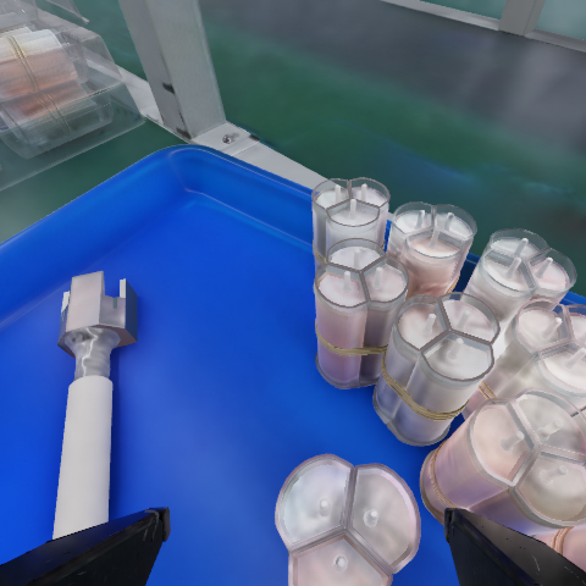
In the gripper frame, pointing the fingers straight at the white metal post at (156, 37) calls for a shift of 11.9 centimetres to the left and 19.8 centimetres up.
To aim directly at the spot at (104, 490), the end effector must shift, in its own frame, down.
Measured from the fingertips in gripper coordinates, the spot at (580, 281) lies 15.4 centimetres to the right, 3.3 centimetres up and 15.9 centimetres forward.
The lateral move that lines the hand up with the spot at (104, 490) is 8.2 centimetres to the left.
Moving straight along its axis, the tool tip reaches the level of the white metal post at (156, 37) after 20.2 centimetres.
